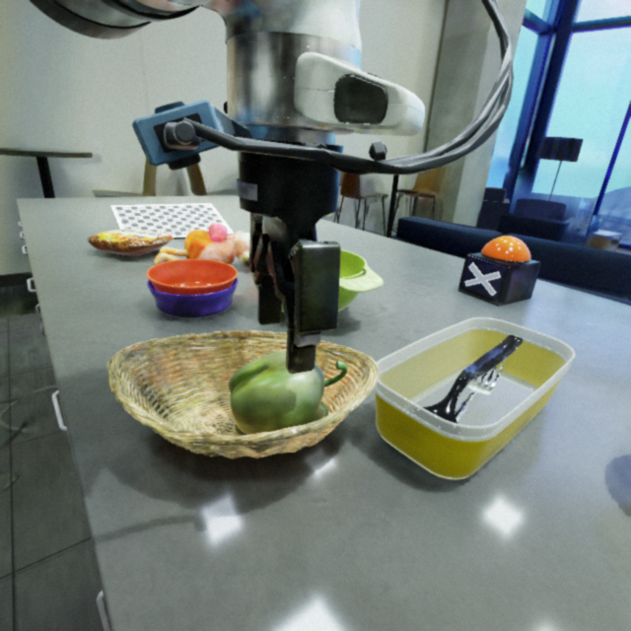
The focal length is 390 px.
Operator: what depth is the orange bowl at (215, 274) at
Answer in a sentence.
Robot: The camera is 67.7 cm from the orange bowl at (215, 274).
Operator: What's the depth of the spot at pixel (224, 324) in this frame? Tell me briefly.
Robot: 58.4 cm from the camera.
Operator: Would you say the black spoon at (497, 357) sits under 94 cm away from the camera? Reply YES or NO.
Robot: YES
Operator: Which has more distance from the camera: the wicker basket at (201, 437) or the purple bowl at (179, 309)? Answer in a sentence.
Robot: I think the purple bowl.
Operator: What's the camera's distance to the black box at (482, 272)? Tell me briefly.
Robot: Estimated at 74.3 cm.
